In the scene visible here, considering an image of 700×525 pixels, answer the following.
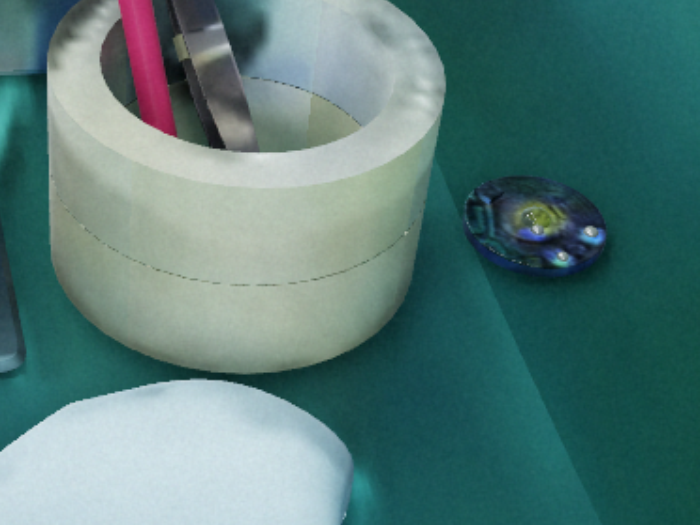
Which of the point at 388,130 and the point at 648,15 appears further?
the point at 648,15

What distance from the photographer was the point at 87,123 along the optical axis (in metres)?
0.37

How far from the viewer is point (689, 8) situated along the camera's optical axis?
0.55m

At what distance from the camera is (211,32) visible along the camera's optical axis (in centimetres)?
41.0

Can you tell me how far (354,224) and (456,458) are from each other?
0.06 metres

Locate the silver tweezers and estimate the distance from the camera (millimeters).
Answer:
(219, 110), 406 millimeters

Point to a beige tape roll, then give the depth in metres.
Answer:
(151, 296), 0.383 metres

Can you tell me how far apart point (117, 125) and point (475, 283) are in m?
0.12

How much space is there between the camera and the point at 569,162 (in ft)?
1.57

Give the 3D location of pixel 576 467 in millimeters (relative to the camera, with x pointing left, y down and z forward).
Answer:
(-55, 50, 386)

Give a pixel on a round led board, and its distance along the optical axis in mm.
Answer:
[563,230], 446 mm

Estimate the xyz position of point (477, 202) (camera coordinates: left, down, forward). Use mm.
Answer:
(-36, -17, 452)

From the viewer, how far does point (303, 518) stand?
0.33 metres

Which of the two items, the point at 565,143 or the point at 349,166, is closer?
the point at 349,166

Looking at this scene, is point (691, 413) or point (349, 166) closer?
point (349, 166)

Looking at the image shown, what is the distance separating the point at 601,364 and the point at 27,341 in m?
0.15

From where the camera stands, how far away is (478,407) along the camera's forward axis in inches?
15.63

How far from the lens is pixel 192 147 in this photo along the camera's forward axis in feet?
1.20

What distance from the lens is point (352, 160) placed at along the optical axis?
36.8cm

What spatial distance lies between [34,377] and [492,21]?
8.66 inches
